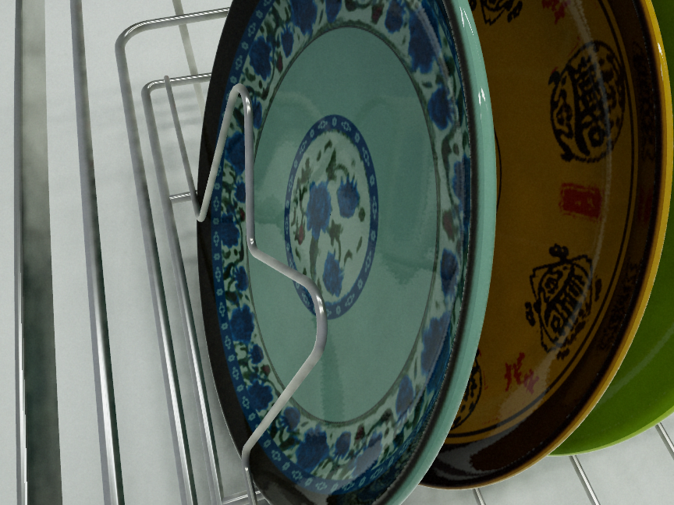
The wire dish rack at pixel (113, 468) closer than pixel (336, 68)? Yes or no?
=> Yes
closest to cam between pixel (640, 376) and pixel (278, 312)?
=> pixel (640, 376)
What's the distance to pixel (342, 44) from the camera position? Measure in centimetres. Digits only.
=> 15.1
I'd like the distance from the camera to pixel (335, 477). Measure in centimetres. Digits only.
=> 14.2
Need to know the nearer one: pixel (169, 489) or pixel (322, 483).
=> pixel (322, 483)
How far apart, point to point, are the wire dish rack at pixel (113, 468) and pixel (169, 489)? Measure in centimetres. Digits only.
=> 8.5
